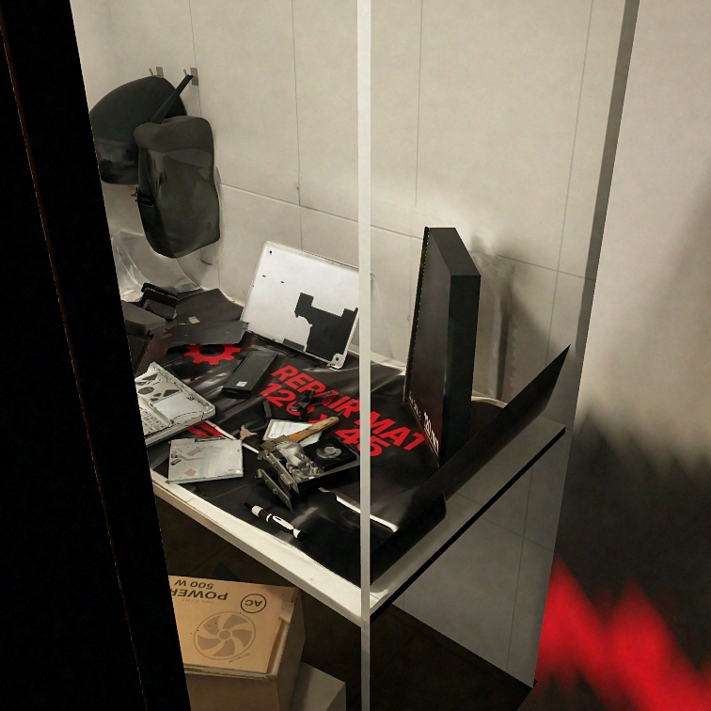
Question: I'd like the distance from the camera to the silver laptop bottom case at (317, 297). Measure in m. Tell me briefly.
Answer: Its depth is about 1.71 metres.

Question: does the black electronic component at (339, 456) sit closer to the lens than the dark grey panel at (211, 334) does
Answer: yes

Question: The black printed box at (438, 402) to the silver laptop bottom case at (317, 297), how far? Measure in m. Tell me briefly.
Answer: They're about 0.51 metres apart.

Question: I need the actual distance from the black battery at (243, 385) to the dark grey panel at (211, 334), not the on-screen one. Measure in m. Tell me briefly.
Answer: I'd say 0.25 metres.

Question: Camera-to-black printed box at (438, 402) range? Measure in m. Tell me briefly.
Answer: Its depth is about 1.30 metres.

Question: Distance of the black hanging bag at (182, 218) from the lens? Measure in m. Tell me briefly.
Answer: The black hanging bag at (182, 218) sits about 1.78 metres away.

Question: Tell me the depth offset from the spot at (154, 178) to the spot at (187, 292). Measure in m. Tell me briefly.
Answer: About 0.30 metres further away.

